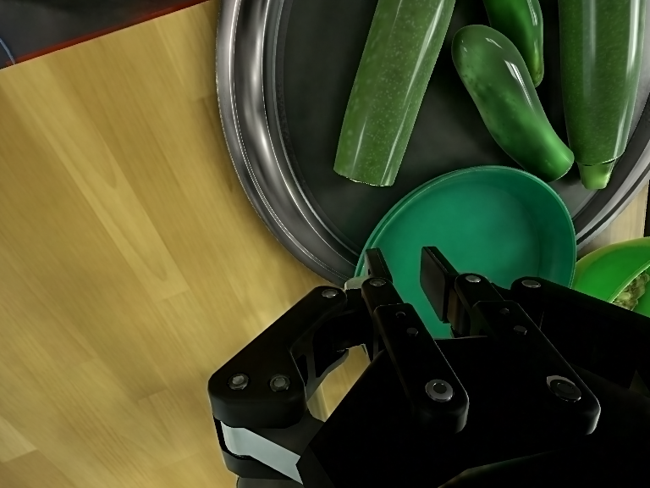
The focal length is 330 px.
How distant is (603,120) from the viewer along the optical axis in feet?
0.727

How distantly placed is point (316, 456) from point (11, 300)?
0.256 metres

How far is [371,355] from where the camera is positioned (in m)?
0.121

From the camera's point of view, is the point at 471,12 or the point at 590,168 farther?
the point at 590,168

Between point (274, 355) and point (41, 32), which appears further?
point (41, 32)

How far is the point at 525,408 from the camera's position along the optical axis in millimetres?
72

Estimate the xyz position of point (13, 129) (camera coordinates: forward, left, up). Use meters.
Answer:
(0.186, 0.174, 0.064)

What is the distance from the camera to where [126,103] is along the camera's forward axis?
19.3 centimetres

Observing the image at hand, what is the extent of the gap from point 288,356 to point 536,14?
24.0cm

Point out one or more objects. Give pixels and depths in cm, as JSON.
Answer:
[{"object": "green vegetable", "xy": [494, 53], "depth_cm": 19.0}, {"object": "green zucchini", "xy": [370, 135], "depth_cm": 18.8}]

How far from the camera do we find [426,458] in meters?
0.062

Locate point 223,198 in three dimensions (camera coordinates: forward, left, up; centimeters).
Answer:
(22.4, 6.8, 3.0)

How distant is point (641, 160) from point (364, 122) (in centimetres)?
25.1

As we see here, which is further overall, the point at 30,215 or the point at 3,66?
the point at 3,66

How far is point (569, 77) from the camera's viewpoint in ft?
0.727

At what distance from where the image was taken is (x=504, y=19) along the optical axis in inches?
7.88

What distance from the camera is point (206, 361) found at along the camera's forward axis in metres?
0.267

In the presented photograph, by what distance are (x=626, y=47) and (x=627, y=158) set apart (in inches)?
4.43
